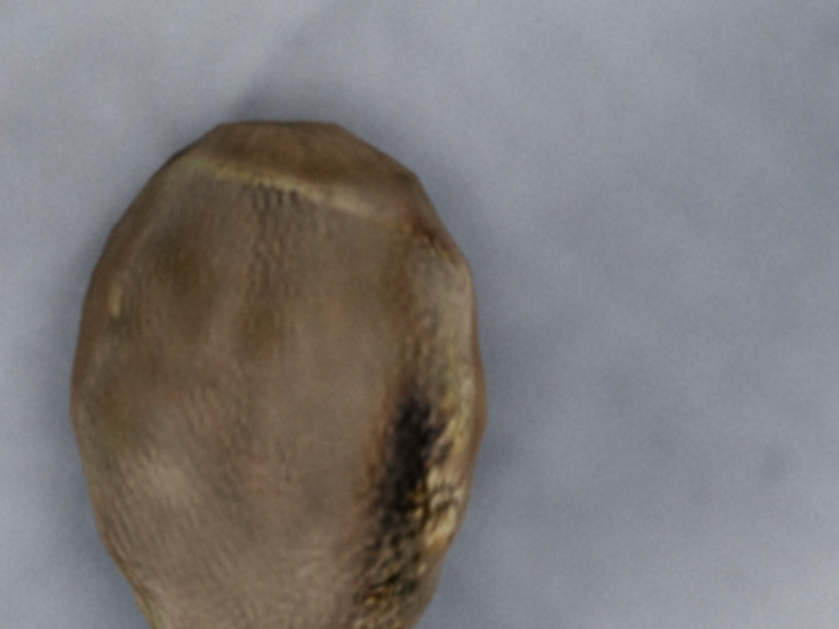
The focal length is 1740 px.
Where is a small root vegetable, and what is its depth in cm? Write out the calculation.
Pixel: (272, 566)
Edges: (69, 414), (487, 414)
Size in pixels = 487 − 69 = 418 px
True size ≈ 3.7 cm
Distance = focal length × true size / size in pixels = 1740 × 3.7 / 418 = 15.4 cm
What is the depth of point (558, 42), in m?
0.175
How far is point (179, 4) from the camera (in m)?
0.170
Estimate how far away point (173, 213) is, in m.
0.148
